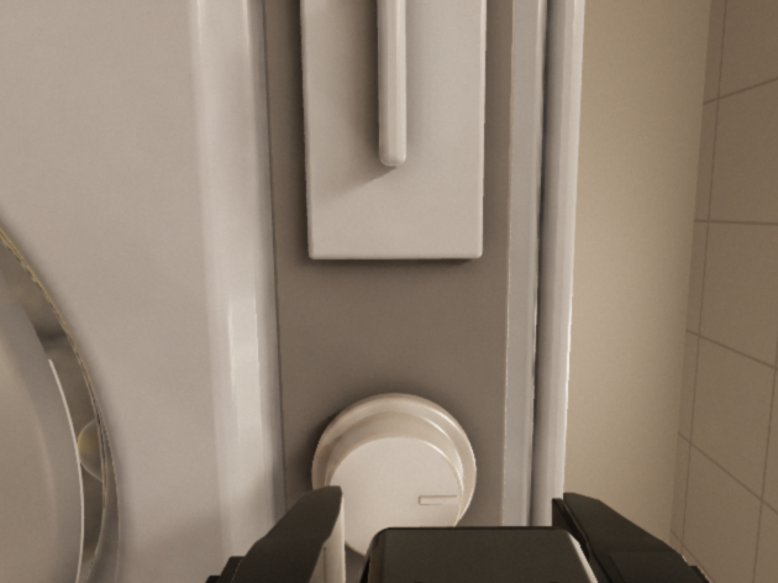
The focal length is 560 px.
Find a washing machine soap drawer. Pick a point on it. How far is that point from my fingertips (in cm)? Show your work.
Where the fingertips would meet: pixel (443, 512), depth ≈ 14.4 cm
Washing machine soap drawer: pixel (379, 78), depth ≈ 14.1 cm
Ahead = object depth - fingertip depth = 14.1 - 14.4 = -0.3 cm
Right of the fingertips ≈ -1.6 cm
Down from the fingertips ≈ -11.1 cm
Total distance = √(ahead² + right² + down²) = √((-0.3)² + (-1.6)² + (-11.1)²) = 11.2 cm
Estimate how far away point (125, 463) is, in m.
0.156
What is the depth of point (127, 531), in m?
0.160
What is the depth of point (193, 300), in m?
0.149
